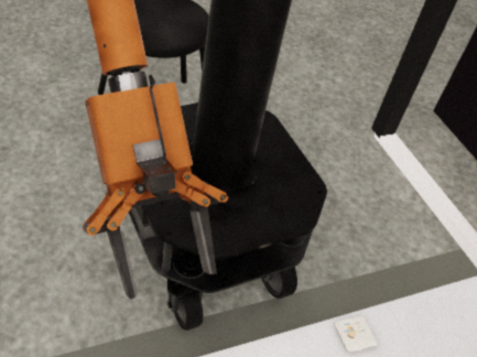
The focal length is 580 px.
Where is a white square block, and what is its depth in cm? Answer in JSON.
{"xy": [356, 327], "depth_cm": 98.7}
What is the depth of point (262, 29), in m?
1.107
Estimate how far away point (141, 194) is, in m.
0.540
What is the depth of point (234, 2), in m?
1.075
